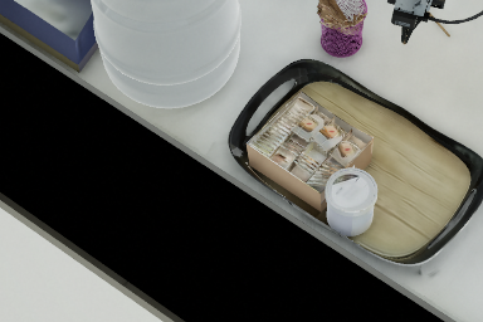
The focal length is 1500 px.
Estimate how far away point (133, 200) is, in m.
3.181
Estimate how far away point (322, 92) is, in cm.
280.5
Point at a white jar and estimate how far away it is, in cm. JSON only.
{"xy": [345, 225], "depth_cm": 261.7}
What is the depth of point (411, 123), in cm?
276.1
